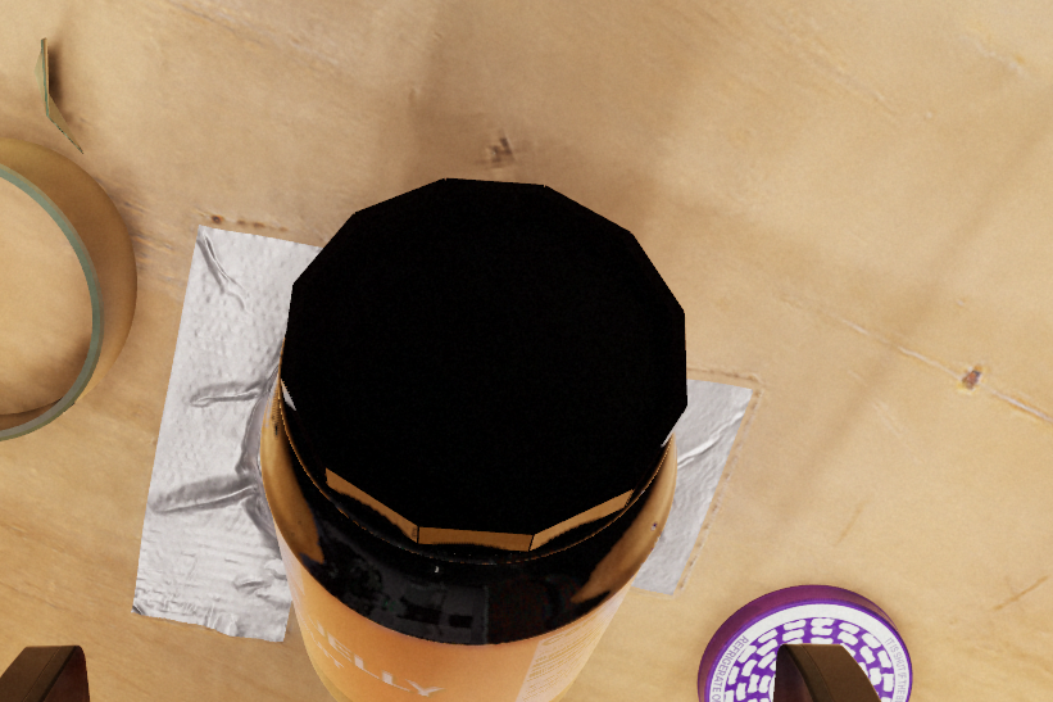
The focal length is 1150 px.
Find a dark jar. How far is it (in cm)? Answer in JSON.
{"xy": [511, 469], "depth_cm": 16.9}
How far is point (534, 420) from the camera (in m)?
0.172
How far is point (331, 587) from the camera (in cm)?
18.5
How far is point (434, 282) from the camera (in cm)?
18.2
